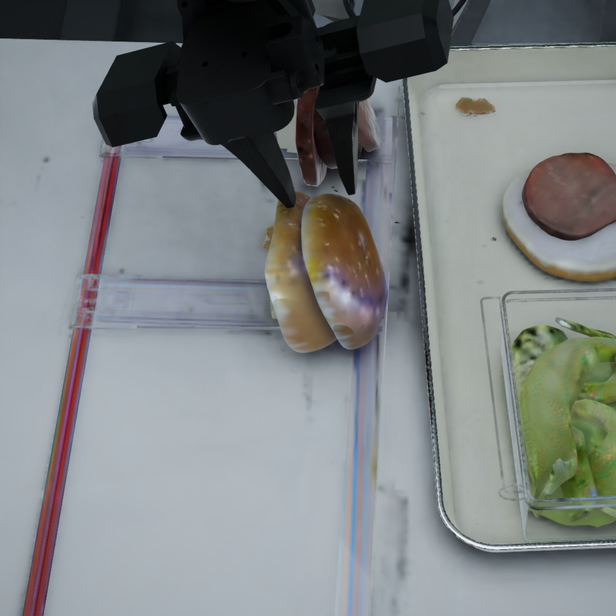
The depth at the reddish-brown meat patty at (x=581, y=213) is 0.883 m.
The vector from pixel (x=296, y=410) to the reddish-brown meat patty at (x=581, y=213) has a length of 0.212 m.
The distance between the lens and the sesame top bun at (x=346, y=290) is 0.797 m.
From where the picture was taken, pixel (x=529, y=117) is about 0.961 m away.
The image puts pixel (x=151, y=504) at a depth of 0.799 m.
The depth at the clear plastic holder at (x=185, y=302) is 0.876 m.
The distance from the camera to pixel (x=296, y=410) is 0.833 m.
